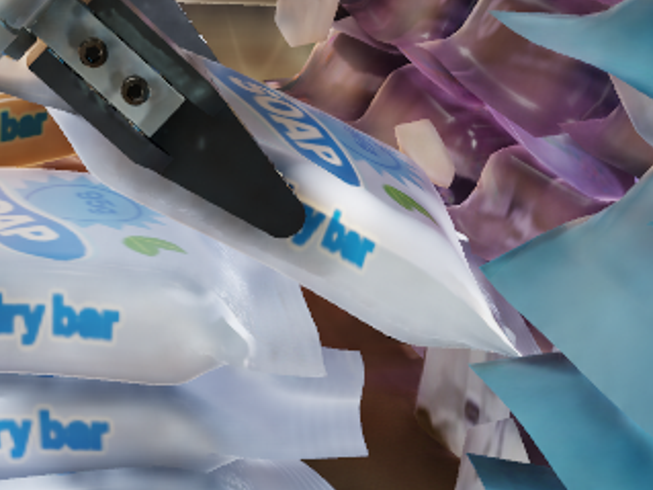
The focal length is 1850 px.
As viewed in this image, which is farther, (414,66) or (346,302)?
(414,66)

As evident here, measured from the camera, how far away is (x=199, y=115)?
1.112 ft

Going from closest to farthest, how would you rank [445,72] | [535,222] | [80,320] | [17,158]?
[80,320]
[535,222]
[445,72]
[17,158]

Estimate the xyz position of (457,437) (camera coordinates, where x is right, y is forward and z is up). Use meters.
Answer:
(0.030, 0.427, -0.045)

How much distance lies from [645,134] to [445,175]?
0.373 feet

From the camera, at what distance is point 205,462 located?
37.7 centimetres

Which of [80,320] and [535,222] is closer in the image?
[80,320]

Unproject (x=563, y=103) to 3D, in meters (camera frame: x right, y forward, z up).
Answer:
(0.051, 0.396, 0.030)

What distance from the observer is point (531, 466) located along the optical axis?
0.335m

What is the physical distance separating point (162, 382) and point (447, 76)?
0.144m

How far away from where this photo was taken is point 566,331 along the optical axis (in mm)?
287

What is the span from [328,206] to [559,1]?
0.294 ft

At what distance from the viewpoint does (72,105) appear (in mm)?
330

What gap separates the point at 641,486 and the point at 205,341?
0.372 ft

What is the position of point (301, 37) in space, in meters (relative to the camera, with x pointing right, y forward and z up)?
(-0.007, 0.562, 0.063)

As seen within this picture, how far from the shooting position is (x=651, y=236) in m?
0.294

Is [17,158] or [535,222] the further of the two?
[17,158]

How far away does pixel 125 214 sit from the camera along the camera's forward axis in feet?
1.314

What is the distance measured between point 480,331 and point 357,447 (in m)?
0.035

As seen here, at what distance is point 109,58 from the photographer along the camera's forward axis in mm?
329

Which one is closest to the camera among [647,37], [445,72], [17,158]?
[647,37]

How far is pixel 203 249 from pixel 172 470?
1.97 inches

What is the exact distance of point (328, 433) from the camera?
38.7cm
